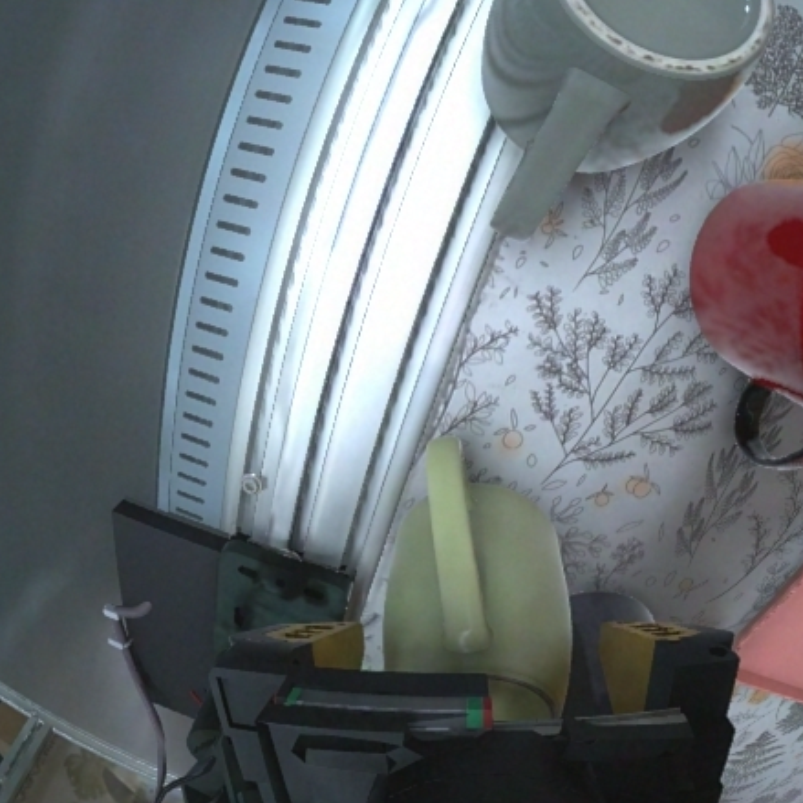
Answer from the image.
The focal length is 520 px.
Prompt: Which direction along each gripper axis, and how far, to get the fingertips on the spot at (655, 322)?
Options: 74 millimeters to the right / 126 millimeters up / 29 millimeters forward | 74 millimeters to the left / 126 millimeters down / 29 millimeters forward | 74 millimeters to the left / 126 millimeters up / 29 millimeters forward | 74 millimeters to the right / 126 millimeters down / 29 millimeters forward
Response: 74 millimeters to the right / 126 millimeters up / 29 millimeters forward

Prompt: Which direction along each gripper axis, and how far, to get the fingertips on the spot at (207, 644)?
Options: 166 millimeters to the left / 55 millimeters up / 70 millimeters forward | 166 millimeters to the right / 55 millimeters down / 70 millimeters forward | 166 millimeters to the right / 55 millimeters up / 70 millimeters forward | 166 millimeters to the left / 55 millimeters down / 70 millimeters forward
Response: 166 millimeters to the left / 55 millimeters down / 70 millimeters forward

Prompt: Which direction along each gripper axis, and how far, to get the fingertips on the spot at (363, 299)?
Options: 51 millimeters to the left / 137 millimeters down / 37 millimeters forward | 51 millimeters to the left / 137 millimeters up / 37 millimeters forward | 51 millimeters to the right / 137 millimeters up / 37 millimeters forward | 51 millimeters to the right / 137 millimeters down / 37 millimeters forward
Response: 51 millimeters to the left / 137 millimeters up / 37 millimeters forward

